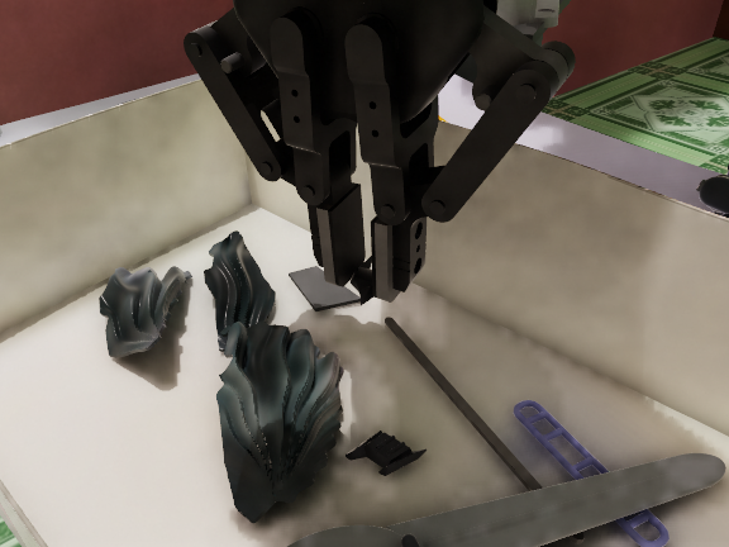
> how far is it the point at (57,357) to the thin grey strip at pixel (491,437)
Use cm. Reply in plain English.
~18 centimeters
> The point at (501,31) nearer to the lens than the point at (314,172)? True or false?
True.
> Estimate the distance between the camera and the point at (618,98). Use cm. Reply in plain English.
Roughly 118 centimeters from the viewpoint.
> How much greater is the camera distance to the point at (382,390) than to the point at (508,31) in cm? Reply in plain English.
It's 7 centimeters farther away.
> Depth order question: does the point at (353,323) come after the thin grey strip at pixel (491,437) going away from the camera? True or false?
True.
